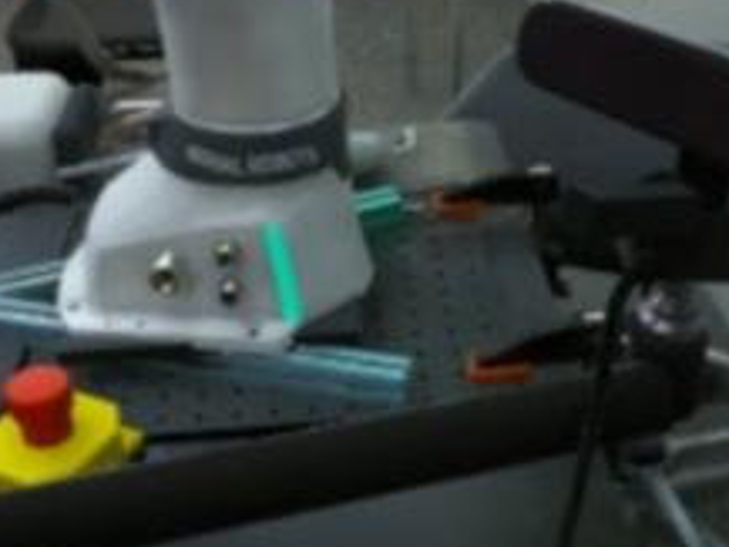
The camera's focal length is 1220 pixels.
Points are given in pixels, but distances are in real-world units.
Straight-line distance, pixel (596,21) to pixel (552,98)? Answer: 1.021 m
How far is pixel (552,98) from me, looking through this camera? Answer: 1.383 m
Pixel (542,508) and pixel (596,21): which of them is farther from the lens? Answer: pixel (542,508)
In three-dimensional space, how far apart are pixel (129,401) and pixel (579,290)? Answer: 1.720 m
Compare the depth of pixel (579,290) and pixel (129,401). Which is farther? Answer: pixel (579,290)
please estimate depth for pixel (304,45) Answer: 0.758 m
